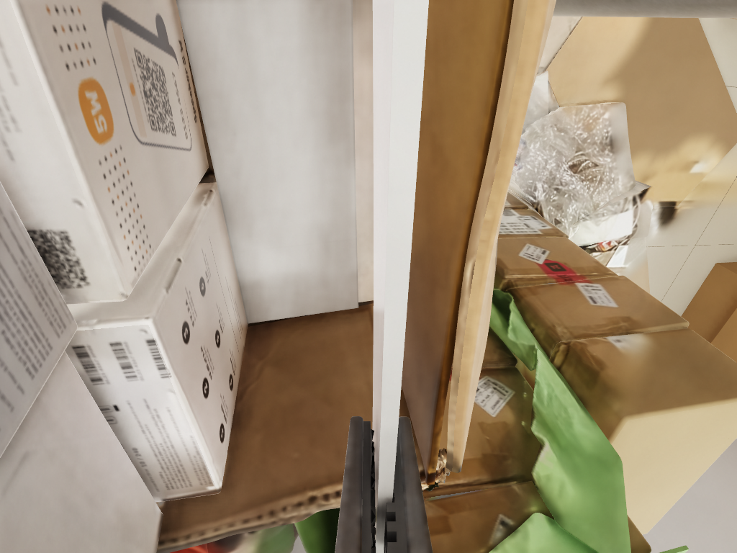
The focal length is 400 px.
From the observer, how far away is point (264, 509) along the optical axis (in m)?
0.226

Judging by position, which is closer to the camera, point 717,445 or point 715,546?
point 717,445

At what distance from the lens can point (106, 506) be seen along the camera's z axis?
15.7cm

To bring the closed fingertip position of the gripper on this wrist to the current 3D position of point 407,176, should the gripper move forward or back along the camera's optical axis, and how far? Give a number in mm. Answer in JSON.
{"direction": "back", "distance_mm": 66}

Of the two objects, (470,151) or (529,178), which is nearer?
(470,151)

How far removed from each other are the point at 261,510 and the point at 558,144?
124.4 cm

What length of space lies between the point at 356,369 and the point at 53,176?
0.231 metres

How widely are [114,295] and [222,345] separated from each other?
0.377 ft

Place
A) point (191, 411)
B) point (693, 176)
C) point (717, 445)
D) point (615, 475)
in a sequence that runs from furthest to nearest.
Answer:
point (693, 176) > point (717, 445) > point (615, 475) > point (191, 411)

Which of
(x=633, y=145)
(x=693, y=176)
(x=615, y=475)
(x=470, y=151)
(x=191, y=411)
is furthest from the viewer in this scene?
(x=693, y=176)

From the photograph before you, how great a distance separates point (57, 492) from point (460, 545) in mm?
412

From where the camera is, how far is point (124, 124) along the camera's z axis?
0.149 metres

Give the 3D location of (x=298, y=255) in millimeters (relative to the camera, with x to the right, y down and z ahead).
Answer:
(-55, -17, 313)

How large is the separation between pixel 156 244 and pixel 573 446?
526 mm

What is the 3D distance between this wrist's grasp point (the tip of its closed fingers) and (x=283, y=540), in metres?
1.023

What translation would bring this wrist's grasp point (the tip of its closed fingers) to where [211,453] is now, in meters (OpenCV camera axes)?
(-0.086, 0.045, 0.095)

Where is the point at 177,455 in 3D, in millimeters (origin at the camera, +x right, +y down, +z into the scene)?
(-95, 89, 198)

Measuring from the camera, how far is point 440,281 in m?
0.187

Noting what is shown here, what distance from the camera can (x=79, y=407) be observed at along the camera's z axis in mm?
149

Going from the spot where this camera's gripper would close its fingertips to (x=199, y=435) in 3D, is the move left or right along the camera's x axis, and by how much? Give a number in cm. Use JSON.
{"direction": "left", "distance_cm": 8.6}

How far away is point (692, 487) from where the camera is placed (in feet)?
4.524

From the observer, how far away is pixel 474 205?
14.9 centimetres

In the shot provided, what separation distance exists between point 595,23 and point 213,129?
1.270 meters

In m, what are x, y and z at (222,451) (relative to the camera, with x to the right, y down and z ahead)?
(-0.085, 0.102, 0.231)

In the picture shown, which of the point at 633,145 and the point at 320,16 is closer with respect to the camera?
the point at 320,16

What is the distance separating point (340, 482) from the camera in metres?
0.236

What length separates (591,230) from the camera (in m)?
1.185
